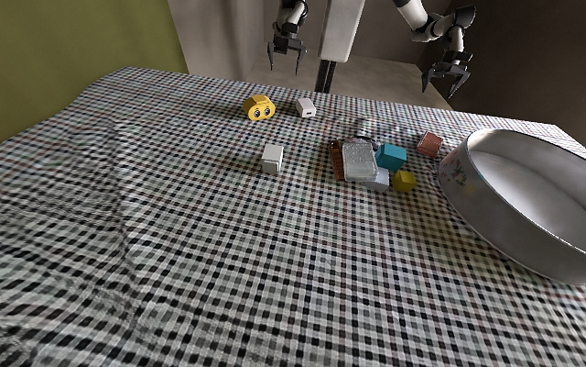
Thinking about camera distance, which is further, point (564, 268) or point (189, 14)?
point (189, 14)

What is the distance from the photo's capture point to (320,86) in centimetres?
128.5

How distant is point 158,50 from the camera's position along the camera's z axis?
63.8 centimetres

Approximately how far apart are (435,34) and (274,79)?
5.431 ft

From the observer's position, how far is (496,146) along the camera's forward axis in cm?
42.1

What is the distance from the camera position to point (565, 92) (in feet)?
4.218

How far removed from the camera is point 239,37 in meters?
1.672

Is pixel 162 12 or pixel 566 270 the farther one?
pixel 162 12

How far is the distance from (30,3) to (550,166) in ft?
3.398

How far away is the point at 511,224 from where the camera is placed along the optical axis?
0.266 m

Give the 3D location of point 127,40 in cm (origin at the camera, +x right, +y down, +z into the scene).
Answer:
(-44.9, -38.7, 51.0)

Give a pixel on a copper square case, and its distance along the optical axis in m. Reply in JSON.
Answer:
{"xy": [428, 148], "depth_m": 0.415}

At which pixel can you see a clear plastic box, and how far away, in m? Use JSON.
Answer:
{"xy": [368, 172], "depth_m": 0.313}

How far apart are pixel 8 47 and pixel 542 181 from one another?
1.010 meters

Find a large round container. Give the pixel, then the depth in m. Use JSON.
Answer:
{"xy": [499, 198], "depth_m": 0.272}

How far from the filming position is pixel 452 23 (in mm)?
671

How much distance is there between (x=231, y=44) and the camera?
1.490 meters

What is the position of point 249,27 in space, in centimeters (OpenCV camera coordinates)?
(-45.5, -162.4, 196.5)

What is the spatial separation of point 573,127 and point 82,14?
2435 mm

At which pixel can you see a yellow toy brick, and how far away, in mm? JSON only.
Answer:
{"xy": [253, 108], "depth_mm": 401}

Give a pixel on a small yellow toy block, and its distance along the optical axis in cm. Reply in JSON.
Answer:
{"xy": [407, 181], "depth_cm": 32.7}

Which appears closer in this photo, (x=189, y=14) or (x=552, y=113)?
(x=189, y=14)

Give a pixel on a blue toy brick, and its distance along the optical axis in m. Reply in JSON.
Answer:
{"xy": [389, 155], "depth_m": 0.326}
